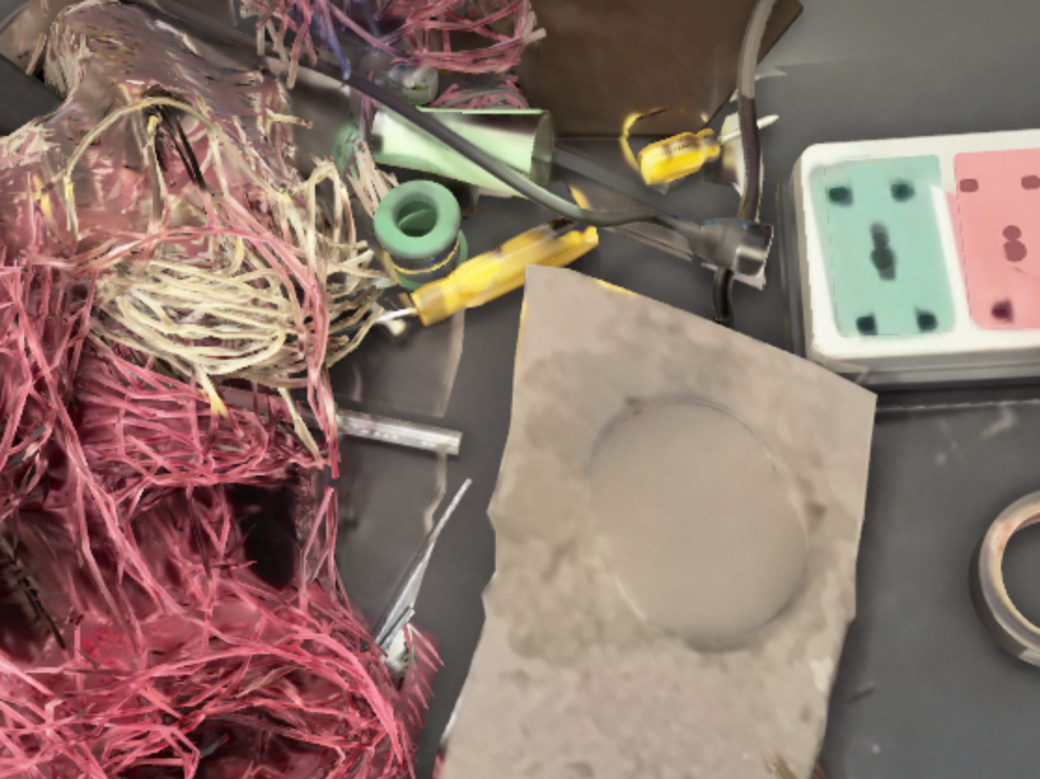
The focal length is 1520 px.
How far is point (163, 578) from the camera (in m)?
0.527
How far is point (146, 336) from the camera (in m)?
0.525
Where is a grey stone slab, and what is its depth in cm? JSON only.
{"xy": [630, 567], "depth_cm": 52.0}
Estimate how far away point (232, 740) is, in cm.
54.0
